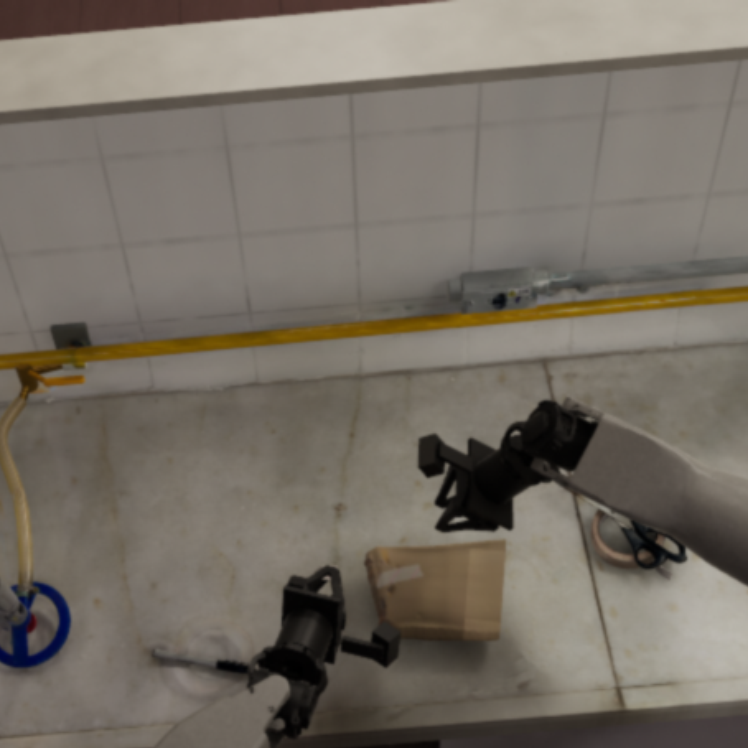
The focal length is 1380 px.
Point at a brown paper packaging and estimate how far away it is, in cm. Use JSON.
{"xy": [417, 598], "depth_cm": 173.7}
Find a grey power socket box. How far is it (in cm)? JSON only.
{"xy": [523, 297], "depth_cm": 187.8}
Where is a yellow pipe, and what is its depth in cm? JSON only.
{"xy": [193, 345], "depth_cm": 193.3}
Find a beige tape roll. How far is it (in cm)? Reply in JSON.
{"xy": [605, 554], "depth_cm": 181.9}
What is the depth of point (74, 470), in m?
1.974
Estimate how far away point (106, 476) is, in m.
1.964
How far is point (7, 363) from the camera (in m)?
1.941
